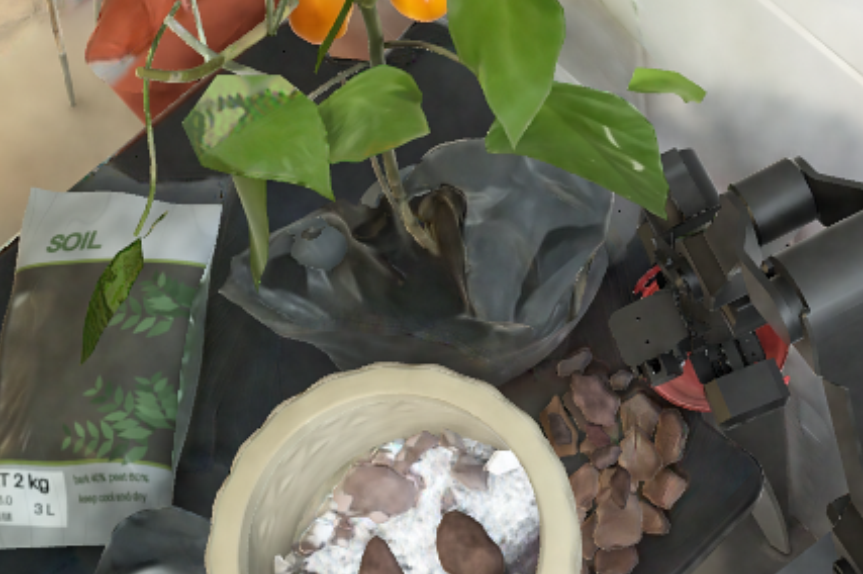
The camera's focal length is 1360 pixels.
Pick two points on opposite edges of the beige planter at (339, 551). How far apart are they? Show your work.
Actual size: about 26.2 cm
Opposite edges: (206, 551), (581, 551)
Size in pixels = 581 - 206 = 375 px
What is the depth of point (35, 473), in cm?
122.9
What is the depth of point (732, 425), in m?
1.08
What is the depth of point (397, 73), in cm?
64.6
